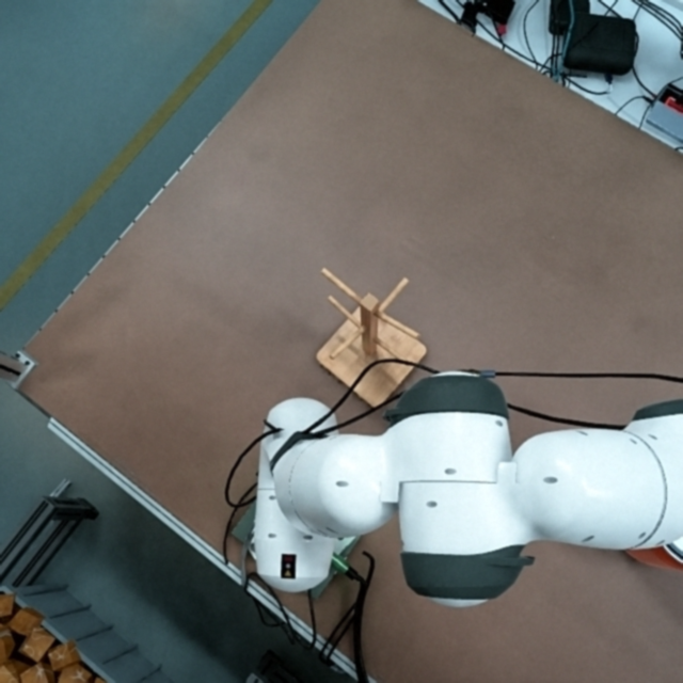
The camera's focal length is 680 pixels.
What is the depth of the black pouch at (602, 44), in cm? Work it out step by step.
Real size ≈ 13.7 cm
Opposite edges: (568, 40), (634, 48)
Apparent size = √((634 - 568)² + (48 - 40)²) = 66 px
Depth = focal length · real size / apparent size = 680 · 13.7 / 66 = 141.2 cm
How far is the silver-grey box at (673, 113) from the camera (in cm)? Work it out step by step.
Real size ≈ 6.5 cm
Opposite edges: (663, 132), (680, 104)
Apparent size = √((680 - 663)² + (132 - 104)²) = 33 px
Depth = focal length · real size / apparent size = 680 · 6.5 / 33 = 133.9 cm
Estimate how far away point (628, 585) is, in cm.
120.6
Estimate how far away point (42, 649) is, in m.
1.64
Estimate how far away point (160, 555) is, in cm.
199.6
